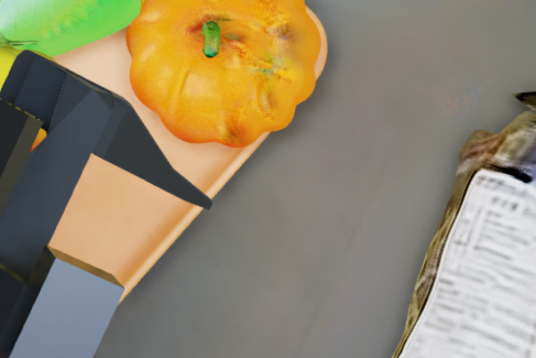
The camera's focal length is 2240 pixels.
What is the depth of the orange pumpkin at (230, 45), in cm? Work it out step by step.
Physical size ≈ 8.2 cm
Endpoints: (134, 92), (305, 9)
Apparent size = √((305 - 134)² + (92 - 9)²) = 190 px
Distance = focal length × physical size / apparent size = 2240 × 8.2 / 190 = 96.7 cm
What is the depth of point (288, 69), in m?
0.952
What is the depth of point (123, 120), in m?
0.711
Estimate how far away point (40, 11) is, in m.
0.964
